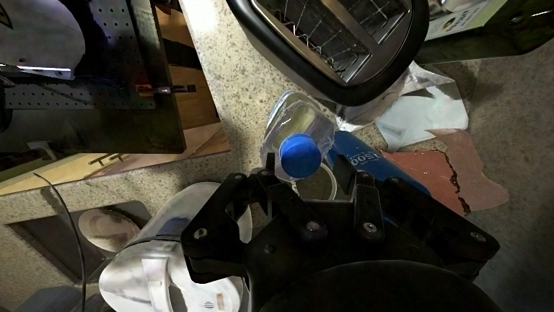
Input: Tell me how far into the scene the spot at (335, 100) sits, measured from the camera.
Output: 23.0 centimetres
Input: How much is the distance from the spot at (238, 41) to the spot at (454, 255)?
Output: 43.3 centimetres
Input: Of the spot at (420, 211) and the spot at (32, 211), which lies nearer to the camera?
Output: the spot at (420, 211)
Input: From where this photo was taken, how far away is the spot at (454, 255)?
Output: 7.8 centimetres
